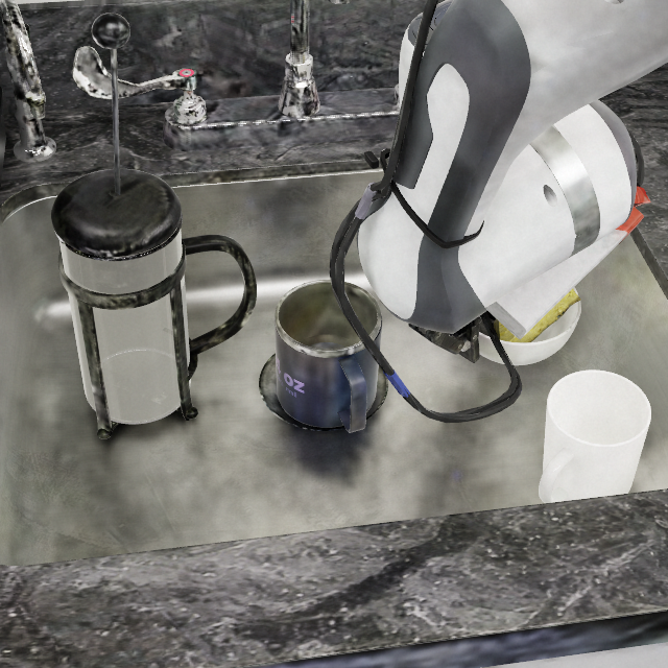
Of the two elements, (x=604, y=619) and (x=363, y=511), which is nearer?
(x=604, y=619)

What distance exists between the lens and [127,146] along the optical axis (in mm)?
970

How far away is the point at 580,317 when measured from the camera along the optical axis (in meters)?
1.010

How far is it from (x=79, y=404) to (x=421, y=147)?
19.54 inches

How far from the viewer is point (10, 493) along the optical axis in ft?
2.757

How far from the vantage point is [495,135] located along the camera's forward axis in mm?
497

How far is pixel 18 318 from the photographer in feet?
3.162

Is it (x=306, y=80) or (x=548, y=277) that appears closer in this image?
(x=548, y=277)

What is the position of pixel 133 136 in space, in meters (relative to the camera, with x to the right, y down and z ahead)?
(-0.185, -0.183, 0.982)

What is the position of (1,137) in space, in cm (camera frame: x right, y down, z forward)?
(-29.3, -17.3, 93.7)

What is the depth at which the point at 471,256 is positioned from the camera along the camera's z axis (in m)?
0.605

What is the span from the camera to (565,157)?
62.9 cm

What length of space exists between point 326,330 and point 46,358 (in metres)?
0.257

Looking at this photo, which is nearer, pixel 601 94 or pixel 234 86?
pixel 601 94

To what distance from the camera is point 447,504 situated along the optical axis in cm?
86.3

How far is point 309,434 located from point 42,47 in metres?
0.427

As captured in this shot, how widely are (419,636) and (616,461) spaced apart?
10.39 inches
